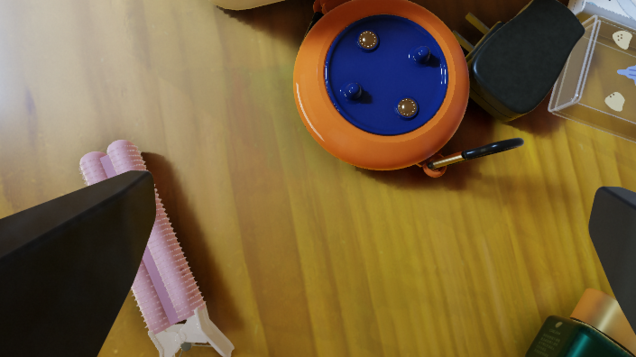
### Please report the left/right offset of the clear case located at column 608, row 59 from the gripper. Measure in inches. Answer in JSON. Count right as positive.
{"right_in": 5}

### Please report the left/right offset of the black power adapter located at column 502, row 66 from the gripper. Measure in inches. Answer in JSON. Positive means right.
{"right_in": 3}

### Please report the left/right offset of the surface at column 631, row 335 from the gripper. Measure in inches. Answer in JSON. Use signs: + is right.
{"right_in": 5}

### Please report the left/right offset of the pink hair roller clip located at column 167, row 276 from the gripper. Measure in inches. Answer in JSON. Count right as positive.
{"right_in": -3}

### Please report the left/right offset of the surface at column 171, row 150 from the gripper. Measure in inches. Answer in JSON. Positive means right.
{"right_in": -3}

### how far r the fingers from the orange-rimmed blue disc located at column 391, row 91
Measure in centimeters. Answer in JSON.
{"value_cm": 14}

